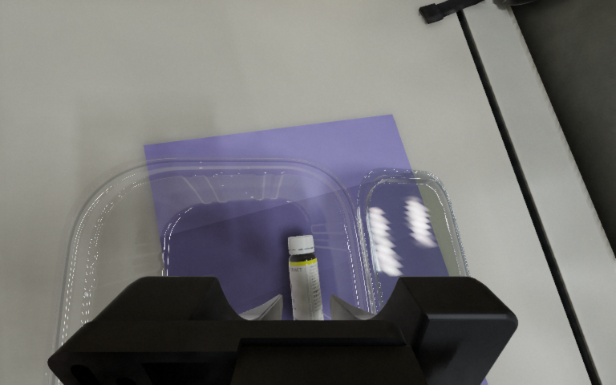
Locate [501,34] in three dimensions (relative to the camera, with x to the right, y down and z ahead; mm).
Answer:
(354, -288, 358)

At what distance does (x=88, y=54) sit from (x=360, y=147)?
0.260 m

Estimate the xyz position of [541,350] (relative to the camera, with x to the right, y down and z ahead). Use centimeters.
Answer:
(28.1, 19.1, 23.6)

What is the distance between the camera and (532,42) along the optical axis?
1.233ft

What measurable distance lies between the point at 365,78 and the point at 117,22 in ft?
0.836

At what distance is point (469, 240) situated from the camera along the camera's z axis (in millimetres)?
240

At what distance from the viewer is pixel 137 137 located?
0.164 meters

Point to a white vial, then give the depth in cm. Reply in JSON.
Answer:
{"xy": [307, 269], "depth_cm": 15.2}

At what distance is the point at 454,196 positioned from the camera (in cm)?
24.8

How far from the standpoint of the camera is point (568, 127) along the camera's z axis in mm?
350

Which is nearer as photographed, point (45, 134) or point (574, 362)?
point (45, 134)

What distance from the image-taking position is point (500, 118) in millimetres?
312

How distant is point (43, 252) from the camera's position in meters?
0.134

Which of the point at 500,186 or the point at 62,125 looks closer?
the point at 62,125

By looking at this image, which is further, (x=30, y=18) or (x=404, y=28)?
(x=404, y=28)

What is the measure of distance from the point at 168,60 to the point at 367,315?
10.10 inches

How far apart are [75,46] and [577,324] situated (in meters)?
0.643

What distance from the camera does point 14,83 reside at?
0.148 metres
